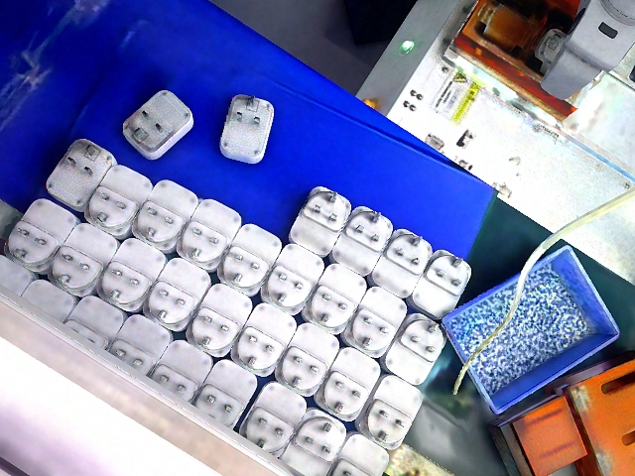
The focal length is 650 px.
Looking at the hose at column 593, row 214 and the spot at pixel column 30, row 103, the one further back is the spot at pixel column 30, row 103.
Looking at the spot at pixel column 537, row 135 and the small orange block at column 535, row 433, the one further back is the spot at pixel column 537, row 135.
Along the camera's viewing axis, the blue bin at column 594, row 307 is 32.2 inches out.
